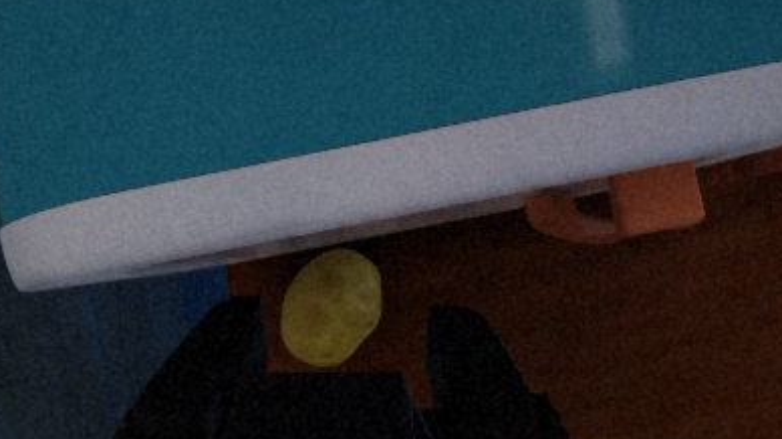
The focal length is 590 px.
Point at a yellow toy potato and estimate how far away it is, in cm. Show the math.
Location: (317, 329)
Opposite edges: (290, 352), (371, 262)
Size in the image = sqrt((371 - 290)^2 + (352 - 262)^2) = 121 px
Physical size: about 4.5 cm
Depth = focal length * physical size / size in the image = 590 * 4.5 / 121 = 21.9 cm
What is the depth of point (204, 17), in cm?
9.4
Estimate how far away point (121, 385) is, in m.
0.330
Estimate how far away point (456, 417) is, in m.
0.132
